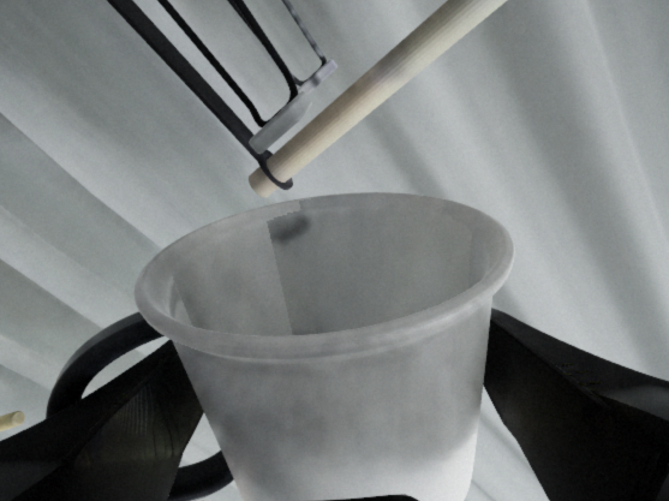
Laterally, the black wire rack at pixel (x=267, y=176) lies away from the gripper tips by 3.0 centimeters left.
Ignoring sideways offset, the black wire rack is ahead of the fingertips along the gripper's pointing direction by 6.4 centimeters.
